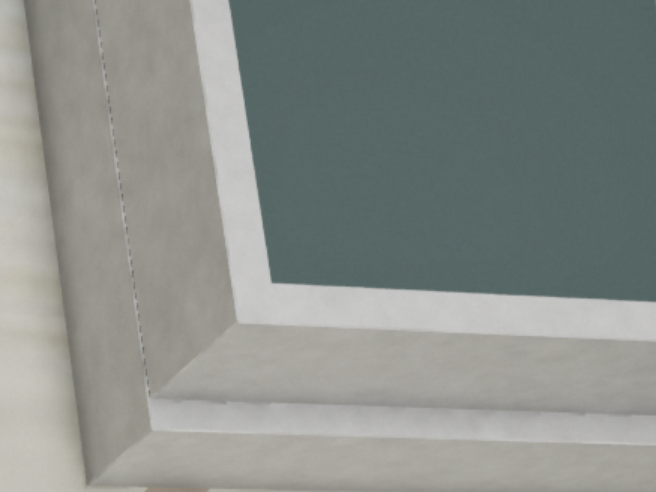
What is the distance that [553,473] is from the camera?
689 mm

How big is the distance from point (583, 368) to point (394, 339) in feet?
0.13

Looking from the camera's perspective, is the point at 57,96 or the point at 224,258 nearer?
the point at 224,258

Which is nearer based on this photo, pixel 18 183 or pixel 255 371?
pixel 255 371

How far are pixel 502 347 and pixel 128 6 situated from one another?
0.270ft

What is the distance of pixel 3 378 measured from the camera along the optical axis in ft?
2.17

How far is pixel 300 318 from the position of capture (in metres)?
0.62

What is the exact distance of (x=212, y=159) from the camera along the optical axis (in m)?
0.62

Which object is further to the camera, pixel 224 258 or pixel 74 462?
pixel 74 462

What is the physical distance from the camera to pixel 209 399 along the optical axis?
2.115ft

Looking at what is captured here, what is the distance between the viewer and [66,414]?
2.179 ft

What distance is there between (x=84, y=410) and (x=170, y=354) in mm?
33

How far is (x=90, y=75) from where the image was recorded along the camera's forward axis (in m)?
0.67

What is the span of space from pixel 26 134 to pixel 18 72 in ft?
0.04

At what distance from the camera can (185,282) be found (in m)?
0.63

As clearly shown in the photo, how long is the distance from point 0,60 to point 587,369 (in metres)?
0.11

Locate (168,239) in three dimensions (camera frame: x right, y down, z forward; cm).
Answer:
(-2.5, -0.1, 63.7)

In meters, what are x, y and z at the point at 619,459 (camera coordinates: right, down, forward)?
(0.050, 0.036, 0.688)

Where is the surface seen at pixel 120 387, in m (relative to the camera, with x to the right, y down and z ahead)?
(-0.033, 0.023, 0.650)

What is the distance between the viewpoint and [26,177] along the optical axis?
0.68 metres

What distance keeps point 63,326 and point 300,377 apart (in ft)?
0.16
